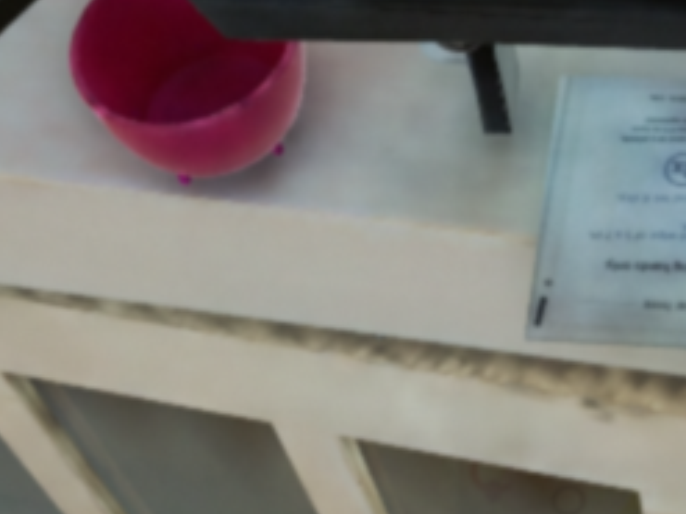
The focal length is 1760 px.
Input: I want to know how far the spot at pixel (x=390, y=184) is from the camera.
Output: It's roughly 450 mm from the lens.
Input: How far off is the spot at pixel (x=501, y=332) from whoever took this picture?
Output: Estimated at 478 mm.
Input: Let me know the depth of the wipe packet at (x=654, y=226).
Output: Depth: 422 mm.
